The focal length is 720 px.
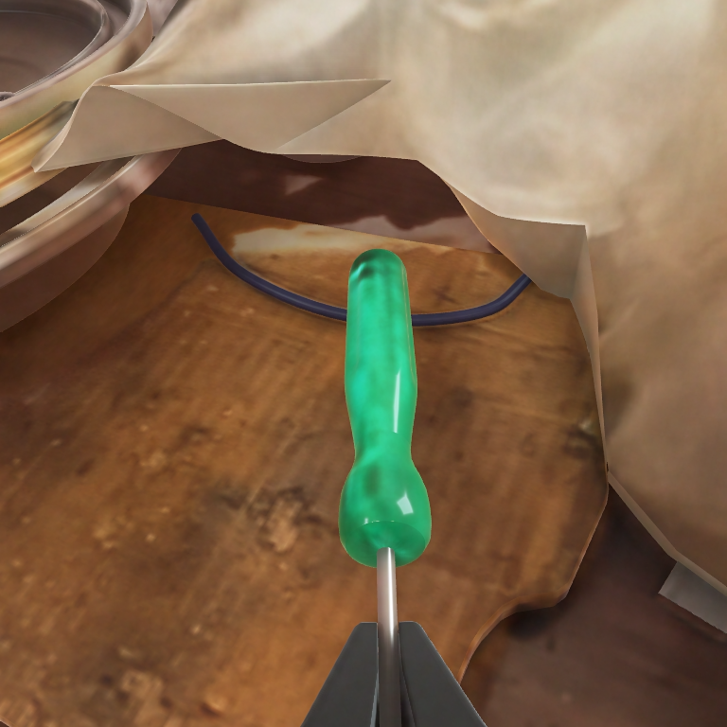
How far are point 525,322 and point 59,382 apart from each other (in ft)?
0.472

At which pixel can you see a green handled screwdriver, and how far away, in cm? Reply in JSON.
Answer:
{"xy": [387, 383], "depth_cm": 14.1}

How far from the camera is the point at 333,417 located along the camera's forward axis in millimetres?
205

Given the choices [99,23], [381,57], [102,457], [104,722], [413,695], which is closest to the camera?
[413,695]

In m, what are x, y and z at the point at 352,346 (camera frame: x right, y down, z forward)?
(-0.002, -0.004, 0.154)

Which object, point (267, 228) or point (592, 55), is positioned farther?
point (267, 228)

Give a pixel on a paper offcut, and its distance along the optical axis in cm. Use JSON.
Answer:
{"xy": [689, 583], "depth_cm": 17.8}

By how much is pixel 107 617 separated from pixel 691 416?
14.3cm

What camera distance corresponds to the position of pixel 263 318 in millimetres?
231

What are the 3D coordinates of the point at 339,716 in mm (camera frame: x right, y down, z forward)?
(-3, 38, 79)

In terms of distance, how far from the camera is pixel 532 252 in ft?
0.697

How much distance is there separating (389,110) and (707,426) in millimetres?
107

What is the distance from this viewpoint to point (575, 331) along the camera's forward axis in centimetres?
22.3

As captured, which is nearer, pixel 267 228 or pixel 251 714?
pixel 251 714

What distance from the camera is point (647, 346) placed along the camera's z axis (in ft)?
0.569

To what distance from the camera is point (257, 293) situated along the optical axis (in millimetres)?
239

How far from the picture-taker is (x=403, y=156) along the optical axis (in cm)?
18.7

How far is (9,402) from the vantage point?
0.213 metres

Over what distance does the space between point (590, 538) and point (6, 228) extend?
0.218 meters
